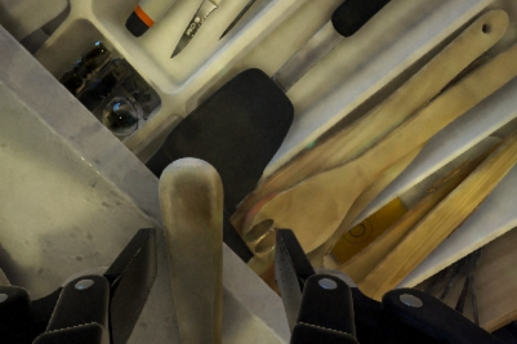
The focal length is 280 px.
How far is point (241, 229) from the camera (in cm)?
24.7
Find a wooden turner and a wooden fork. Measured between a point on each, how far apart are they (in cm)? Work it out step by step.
Wooden turner: at (497, 26), depth ≈ 24.0 cm
Wooden fork: at (299, 210), depth ≈ 24.3 cm
Offset in the image plane ≈ 23.1 cm
Depth offset = 24.3 - 24.0 = 0.3 cm
Straight-line distance = sqrt(offset in the image plane^2 + depth offset^2) = sqrt(23.1^2 + 0.3^2) = 23.1 cm
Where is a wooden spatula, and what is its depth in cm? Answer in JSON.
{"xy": [466, 204], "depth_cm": 26.4}
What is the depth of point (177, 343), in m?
0.156
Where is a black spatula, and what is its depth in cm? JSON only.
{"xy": [264, 119], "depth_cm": 24.9}
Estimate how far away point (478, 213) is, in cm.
28.0
